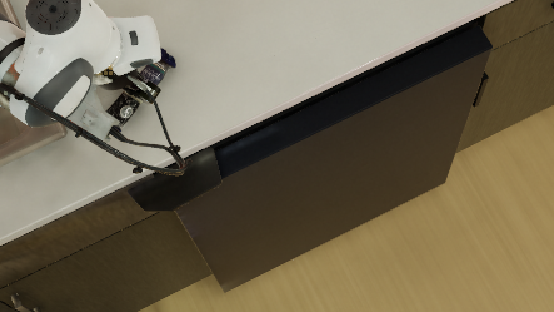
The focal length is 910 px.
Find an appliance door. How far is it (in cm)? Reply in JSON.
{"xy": [355, 129], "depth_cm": 157.2}
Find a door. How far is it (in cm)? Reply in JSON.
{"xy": [535, 78], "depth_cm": 197.8}
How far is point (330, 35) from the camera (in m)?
1.493
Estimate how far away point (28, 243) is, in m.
1.464
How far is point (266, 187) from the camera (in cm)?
161.9
